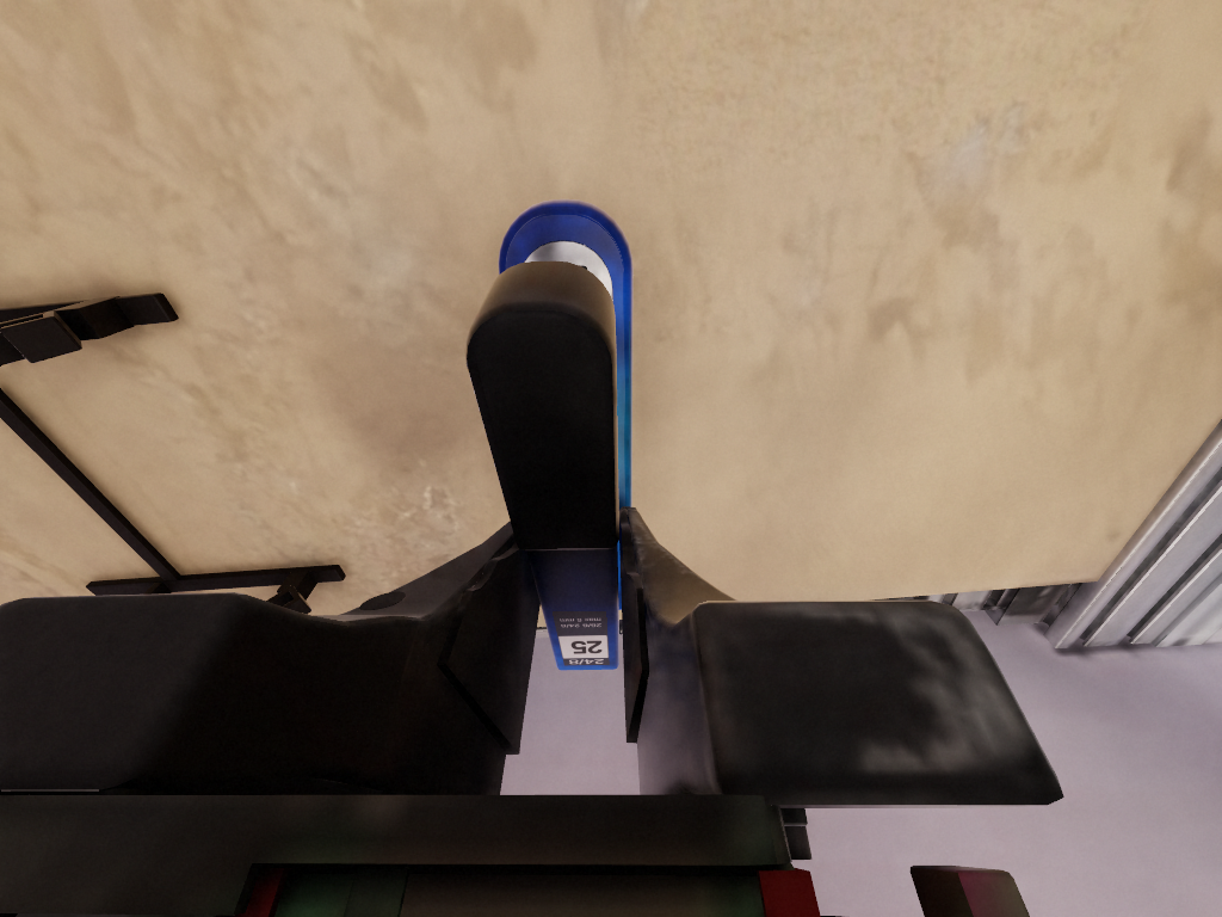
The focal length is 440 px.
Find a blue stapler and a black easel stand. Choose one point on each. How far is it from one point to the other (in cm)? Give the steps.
Blue stapler: pixel (541, 382), depth ~ 7.3 cm
Black easel stand: pixel (168, 580), depth ~ 25.5 cm
Offset in the image plane ~ 25.8 cm
Depth offset = 25.5 - 7.3 = 18.2 cm
Distance = sqrt(offset in the image plane**2 + depth offset**2) = sqrt(25.8**2 + 18.2**2) = 31.6 cm
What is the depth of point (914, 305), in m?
0.173
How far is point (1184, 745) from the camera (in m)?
0.251
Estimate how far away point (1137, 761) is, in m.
0.248
